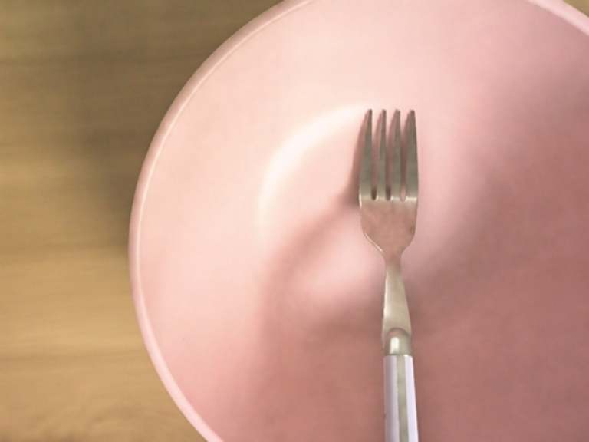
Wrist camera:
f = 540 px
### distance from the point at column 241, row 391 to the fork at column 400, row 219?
105 mm.

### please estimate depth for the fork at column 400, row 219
254 mm.

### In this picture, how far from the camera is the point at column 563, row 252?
245 mm.

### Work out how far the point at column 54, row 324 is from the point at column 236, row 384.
118 mm.

